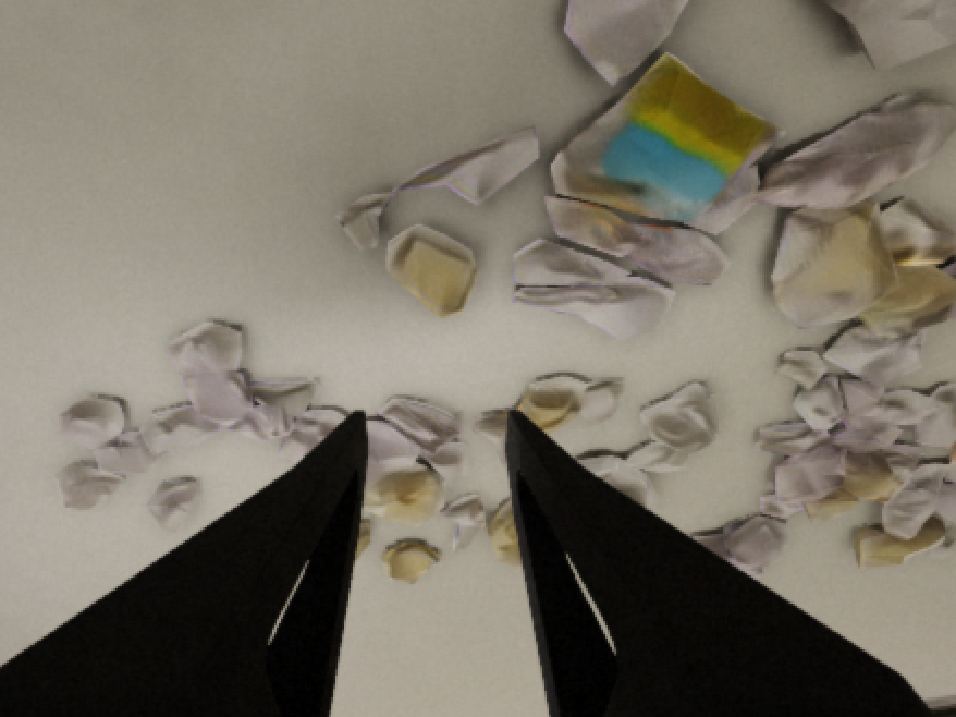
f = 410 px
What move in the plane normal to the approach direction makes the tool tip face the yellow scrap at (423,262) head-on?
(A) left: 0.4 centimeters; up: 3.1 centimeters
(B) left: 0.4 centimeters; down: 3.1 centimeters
A
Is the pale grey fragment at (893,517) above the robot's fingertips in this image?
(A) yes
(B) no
B
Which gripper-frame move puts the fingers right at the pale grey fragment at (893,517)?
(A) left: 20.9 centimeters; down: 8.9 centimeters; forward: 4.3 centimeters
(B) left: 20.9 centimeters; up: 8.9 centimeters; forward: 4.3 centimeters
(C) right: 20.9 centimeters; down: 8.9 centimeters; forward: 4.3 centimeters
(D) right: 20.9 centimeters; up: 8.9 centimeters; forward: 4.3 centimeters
C
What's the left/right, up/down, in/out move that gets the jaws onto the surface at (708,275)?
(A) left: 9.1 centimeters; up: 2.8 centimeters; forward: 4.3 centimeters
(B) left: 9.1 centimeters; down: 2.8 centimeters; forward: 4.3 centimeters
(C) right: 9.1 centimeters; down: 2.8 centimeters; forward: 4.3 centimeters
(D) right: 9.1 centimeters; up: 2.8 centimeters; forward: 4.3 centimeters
D
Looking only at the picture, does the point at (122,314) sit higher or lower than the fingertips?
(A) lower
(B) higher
B
